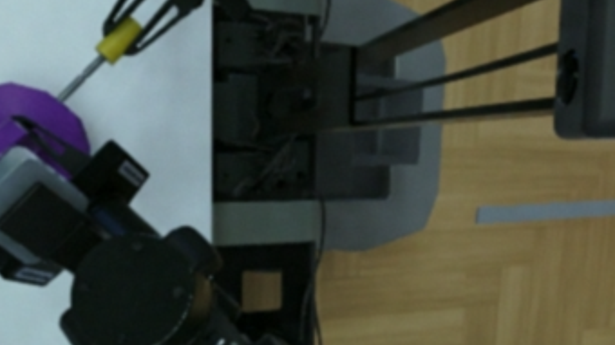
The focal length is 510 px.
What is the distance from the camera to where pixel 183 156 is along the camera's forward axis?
20.26 inches

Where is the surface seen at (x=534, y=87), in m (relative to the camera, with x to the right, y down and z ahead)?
(0.664, -0.244, 1.554)

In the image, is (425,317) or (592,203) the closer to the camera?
(425,317)

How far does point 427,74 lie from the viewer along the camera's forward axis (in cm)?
115.1

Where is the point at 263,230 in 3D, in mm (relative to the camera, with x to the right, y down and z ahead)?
(-58, 76, 649)

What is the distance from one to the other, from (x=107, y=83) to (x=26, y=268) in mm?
229

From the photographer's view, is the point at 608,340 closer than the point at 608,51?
No

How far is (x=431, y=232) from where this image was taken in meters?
1.46

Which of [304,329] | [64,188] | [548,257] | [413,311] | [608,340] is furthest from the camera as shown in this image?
[608,340]

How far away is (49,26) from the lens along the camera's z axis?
1.538ft

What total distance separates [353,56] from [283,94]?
26.8 cm

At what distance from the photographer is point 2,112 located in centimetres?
38.7

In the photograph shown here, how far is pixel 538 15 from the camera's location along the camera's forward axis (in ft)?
5.06

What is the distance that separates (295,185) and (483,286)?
104.5 cm

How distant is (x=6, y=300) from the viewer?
0.46m

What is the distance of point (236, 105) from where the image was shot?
63.5cm

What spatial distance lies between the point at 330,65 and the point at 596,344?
1.73 metres

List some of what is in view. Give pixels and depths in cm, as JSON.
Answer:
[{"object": "pin", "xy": [114, 49], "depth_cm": 38.1}]
